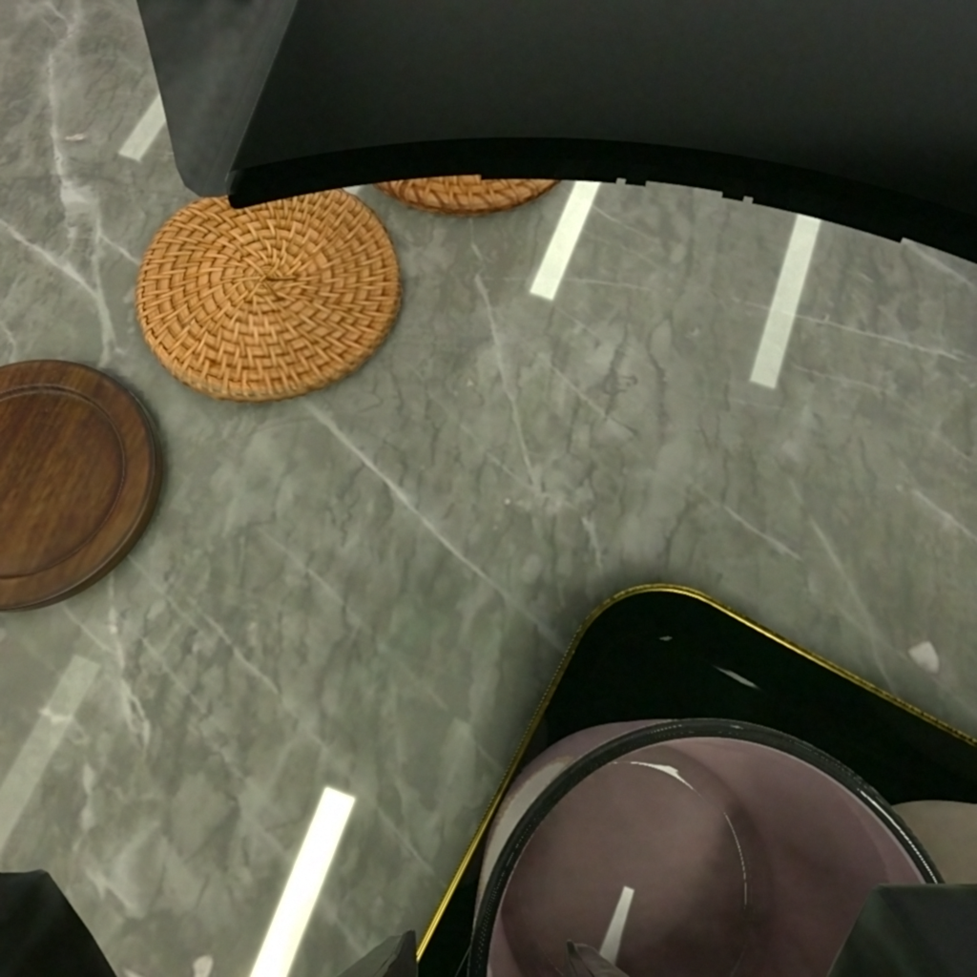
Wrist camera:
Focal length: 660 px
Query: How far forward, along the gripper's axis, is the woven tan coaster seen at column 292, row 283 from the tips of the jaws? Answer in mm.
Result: Approx. 172 mm
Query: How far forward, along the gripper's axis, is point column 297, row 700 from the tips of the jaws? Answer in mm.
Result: Approx. 94 mm
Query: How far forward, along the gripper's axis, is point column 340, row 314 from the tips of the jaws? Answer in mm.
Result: Approx. 165 mm
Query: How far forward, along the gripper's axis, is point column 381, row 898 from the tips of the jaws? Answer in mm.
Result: Approx. 63 mm
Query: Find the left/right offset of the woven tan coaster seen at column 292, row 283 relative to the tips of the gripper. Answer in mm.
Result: 74 mm left
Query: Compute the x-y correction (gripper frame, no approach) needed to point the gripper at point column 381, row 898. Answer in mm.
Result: 31 mm left, 65 mm down
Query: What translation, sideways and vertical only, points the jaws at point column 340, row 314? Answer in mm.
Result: 54 mm left, 102 mm up
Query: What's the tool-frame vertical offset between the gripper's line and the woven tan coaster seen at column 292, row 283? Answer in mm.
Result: 113 mm up
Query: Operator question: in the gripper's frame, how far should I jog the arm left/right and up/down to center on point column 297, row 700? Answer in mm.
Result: 60 mm left, 18 mm down
